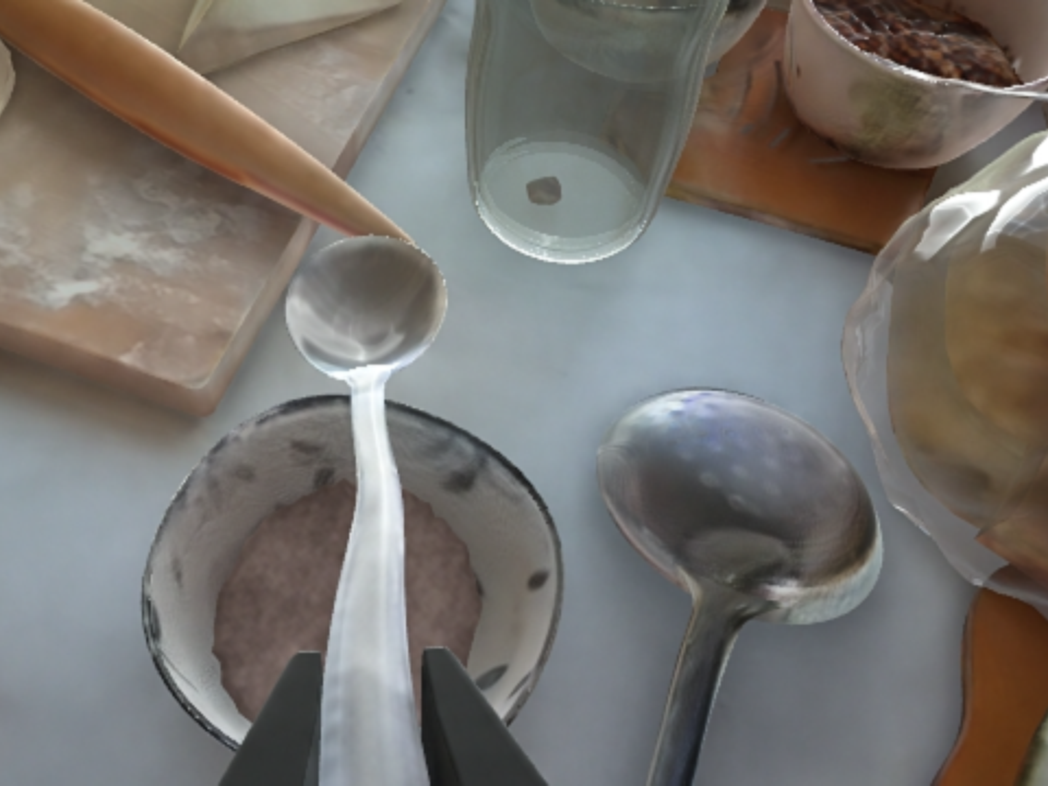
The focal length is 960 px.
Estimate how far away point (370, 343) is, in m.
0.230
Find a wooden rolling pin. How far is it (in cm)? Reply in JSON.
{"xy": [239, 149], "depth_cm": 35.9}
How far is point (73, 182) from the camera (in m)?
0.382
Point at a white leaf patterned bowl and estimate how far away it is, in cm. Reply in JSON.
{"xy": [293, 435], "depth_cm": 29.9}
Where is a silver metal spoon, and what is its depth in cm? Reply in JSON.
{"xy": [372, 721], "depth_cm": 9.9}
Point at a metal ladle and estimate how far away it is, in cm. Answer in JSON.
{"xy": [815, 527], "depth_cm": 29.5}
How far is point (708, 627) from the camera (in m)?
0.284
